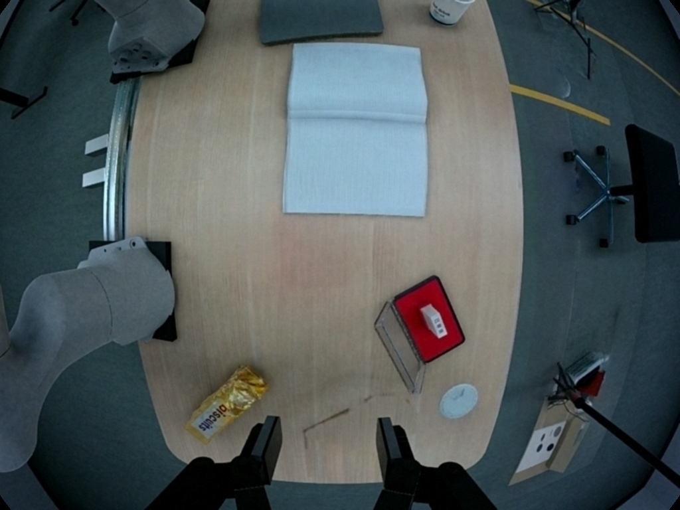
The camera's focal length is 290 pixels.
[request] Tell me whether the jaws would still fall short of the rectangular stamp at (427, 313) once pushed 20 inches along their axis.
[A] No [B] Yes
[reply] A
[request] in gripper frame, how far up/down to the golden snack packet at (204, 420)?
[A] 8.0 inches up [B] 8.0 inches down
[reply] B
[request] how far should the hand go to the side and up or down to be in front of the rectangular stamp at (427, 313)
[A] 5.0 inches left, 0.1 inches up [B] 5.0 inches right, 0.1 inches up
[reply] B
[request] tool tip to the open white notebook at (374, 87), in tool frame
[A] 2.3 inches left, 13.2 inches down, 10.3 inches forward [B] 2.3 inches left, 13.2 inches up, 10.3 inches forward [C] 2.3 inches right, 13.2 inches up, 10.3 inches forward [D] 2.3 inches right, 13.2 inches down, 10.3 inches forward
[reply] C
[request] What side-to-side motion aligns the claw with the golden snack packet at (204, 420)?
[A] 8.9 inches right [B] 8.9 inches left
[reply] B
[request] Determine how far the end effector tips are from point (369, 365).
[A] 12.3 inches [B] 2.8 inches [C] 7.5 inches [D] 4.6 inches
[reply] A
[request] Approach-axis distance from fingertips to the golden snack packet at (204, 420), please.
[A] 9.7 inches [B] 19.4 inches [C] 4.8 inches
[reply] A
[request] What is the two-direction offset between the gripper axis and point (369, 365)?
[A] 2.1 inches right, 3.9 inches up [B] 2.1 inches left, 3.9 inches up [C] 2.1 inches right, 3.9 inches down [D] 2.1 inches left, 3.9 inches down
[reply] C
